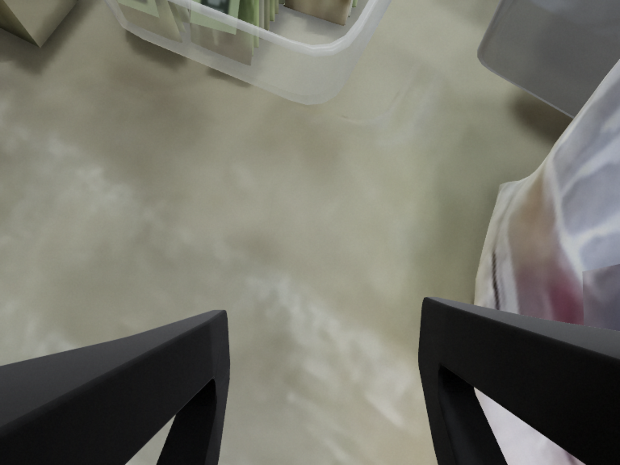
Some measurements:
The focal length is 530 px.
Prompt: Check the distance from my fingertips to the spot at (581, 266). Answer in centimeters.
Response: 10.8 cm.

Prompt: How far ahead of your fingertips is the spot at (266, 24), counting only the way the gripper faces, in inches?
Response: 9.1 in.

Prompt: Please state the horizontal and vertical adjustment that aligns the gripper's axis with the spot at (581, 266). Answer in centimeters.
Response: 8.4 cm to the right, then 1.3 cm down.

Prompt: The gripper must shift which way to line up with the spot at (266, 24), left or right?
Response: Left.

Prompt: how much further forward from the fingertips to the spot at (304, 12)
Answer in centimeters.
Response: 24.0 cm.

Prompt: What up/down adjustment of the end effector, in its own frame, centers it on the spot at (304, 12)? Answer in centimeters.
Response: 7.2 cm up.

